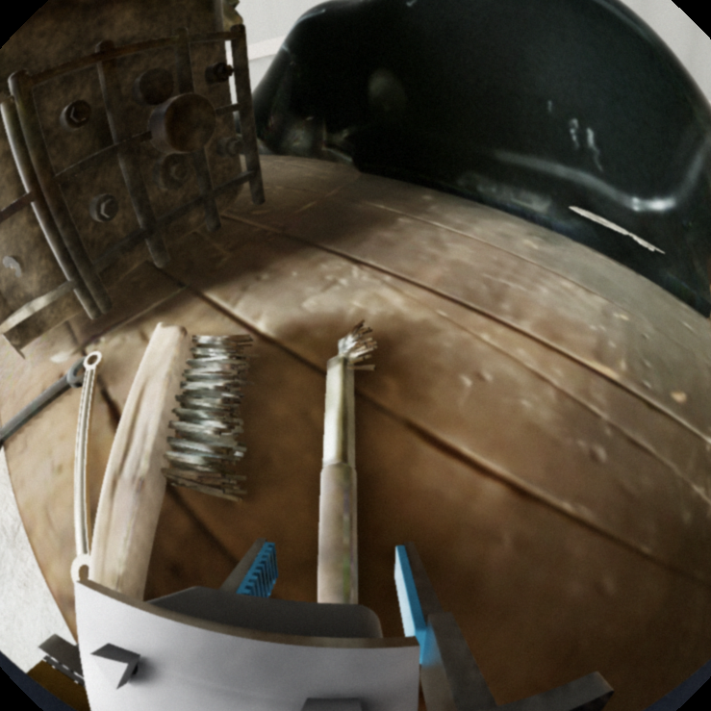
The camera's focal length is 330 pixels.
The distance of the grey open-end wrench at (x=28, y=410) from the small round brush at (x=330, y=548) is about 10 in.
Between the spot at pixel (x=484, y=101) and the silver combination wrench at (x=80, y=527), the more distant from the lens is the spot at pixel (x=484, y=101).
Seen from the camera, the spot at pixel (x=106, y=163) lies at a depth of 7 in.
